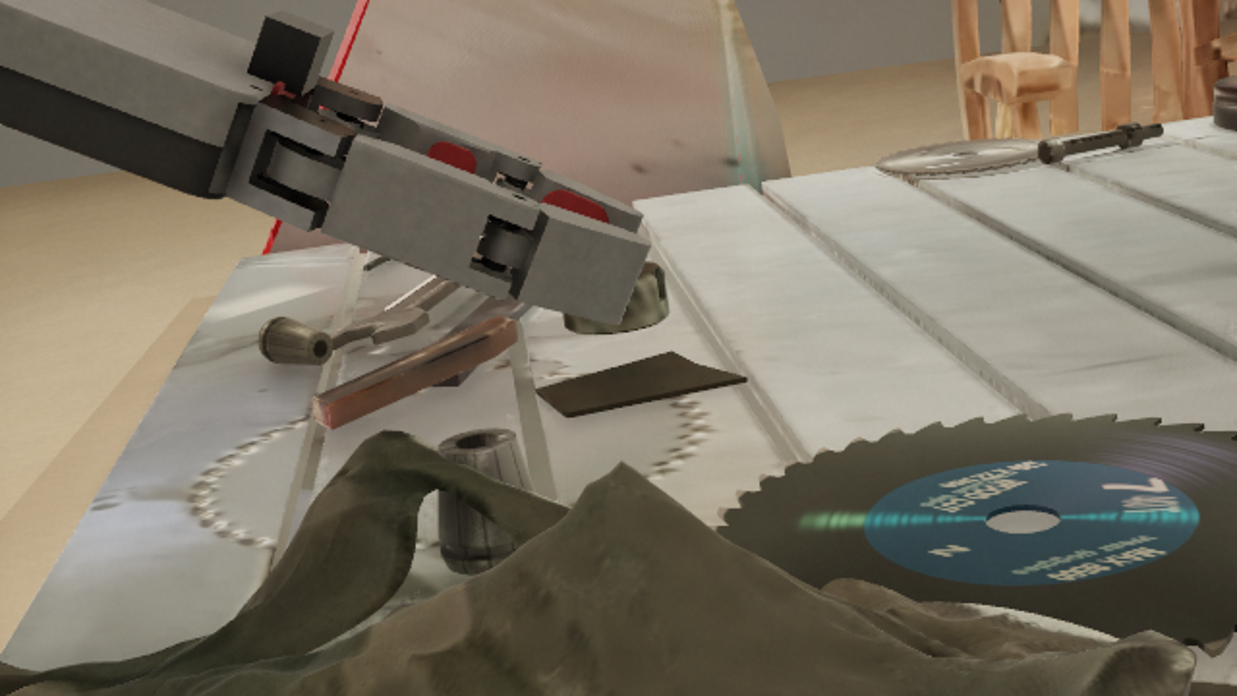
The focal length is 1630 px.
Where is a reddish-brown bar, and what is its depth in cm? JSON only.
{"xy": [441, 364], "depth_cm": 70.0}
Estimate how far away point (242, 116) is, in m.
0.58
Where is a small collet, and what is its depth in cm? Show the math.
Pixel: (306, 348)
Edges: (257, 341), (331, 341)
Size in the image = 331 - 257 = 74 px
True size ≈ 3.8 cm
Distance = focal length * true size / size in the image = 1630 * 3.8 / 74 = 83.7 cm
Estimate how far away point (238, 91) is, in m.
0.58
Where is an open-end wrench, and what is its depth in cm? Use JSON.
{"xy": [408, 321], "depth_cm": 79.1}
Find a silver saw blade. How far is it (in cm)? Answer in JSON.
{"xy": [1006, 151], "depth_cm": 107.4}
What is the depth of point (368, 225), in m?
0.59
